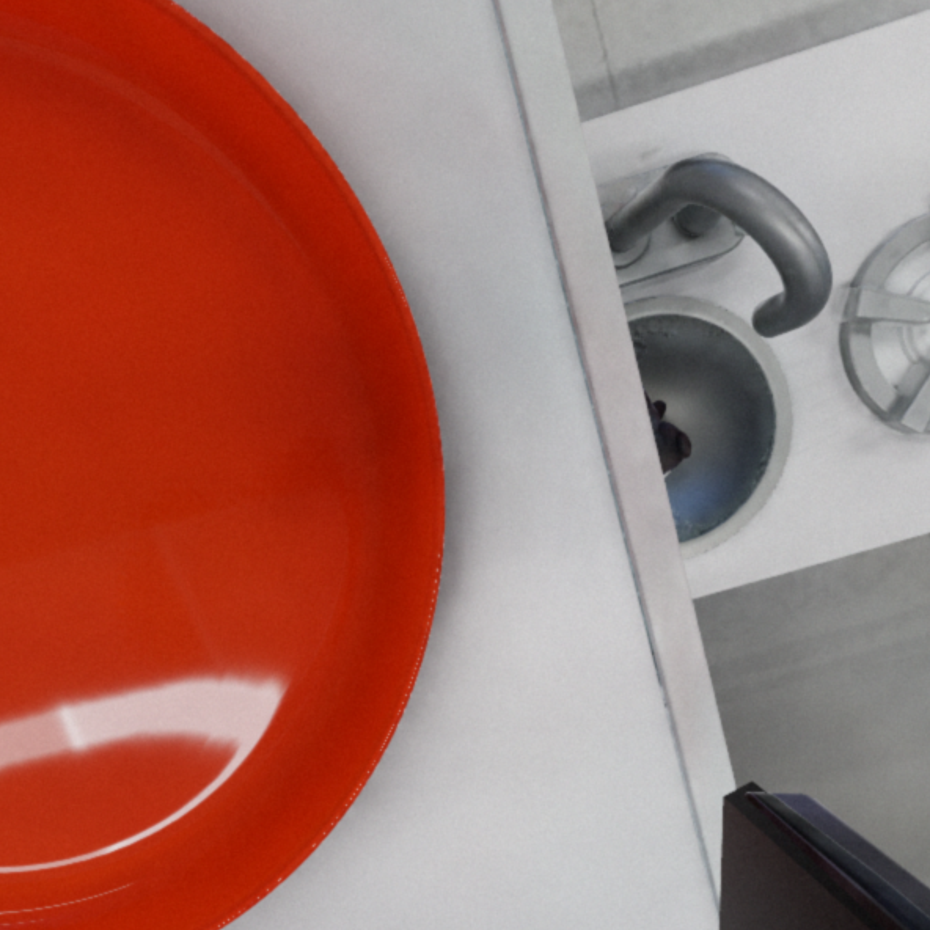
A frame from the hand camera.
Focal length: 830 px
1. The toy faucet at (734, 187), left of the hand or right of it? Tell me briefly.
Easy: right.
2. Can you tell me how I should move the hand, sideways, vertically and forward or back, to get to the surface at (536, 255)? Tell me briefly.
The move is 34 millimetres right, 76 millimetres up and 73 millimetres forward.
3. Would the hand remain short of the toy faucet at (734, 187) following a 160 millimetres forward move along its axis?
yes
